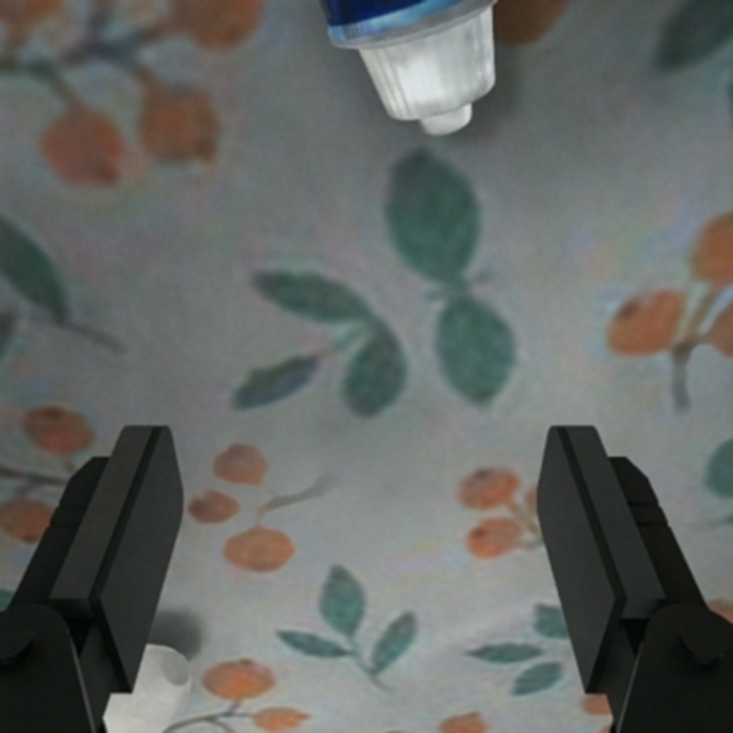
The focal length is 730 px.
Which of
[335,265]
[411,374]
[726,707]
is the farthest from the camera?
[411,374]

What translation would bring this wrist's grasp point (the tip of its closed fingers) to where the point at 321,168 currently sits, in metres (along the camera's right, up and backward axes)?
(-0.010, 0.067, -0.053)

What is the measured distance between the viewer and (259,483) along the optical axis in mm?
241

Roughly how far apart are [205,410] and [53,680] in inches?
5.66

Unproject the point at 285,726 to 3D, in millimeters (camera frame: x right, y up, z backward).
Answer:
(-36, -161, -324)

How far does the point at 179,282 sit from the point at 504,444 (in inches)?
4.43

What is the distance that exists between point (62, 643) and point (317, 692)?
0.248 m

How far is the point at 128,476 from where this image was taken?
0.111 m

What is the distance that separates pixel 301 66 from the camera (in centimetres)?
16.8

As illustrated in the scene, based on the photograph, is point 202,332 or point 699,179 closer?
point 699,179

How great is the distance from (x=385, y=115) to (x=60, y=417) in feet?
0.442

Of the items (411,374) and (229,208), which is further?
(411,374)

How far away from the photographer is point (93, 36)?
164 millimetres

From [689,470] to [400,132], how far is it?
0.149m

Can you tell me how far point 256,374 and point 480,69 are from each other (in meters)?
0.110

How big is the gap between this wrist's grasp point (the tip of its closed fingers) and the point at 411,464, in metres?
0.111

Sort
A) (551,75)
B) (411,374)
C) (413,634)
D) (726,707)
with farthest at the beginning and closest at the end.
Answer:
1. (413,634)
2. (411,374)
3. (551,75)
4. (726,707)

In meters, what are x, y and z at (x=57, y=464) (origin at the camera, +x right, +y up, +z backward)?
(-0.100, -0.032, -0.235)

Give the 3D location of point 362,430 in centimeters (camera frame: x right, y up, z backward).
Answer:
(-0.1, -2.0, -22.9)

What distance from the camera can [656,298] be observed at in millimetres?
204

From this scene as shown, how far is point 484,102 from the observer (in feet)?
0.568

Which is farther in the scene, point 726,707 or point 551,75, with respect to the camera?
point 551,75

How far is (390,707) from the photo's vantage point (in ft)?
1.041

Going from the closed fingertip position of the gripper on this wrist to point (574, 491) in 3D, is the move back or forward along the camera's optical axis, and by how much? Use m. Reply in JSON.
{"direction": "back", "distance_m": 0.019}

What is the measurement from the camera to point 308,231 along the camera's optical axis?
0.191 m

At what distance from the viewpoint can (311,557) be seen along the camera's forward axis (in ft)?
0.860

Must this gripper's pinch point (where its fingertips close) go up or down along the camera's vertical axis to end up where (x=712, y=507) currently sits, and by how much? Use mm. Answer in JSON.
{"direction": "down", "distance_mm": 31}
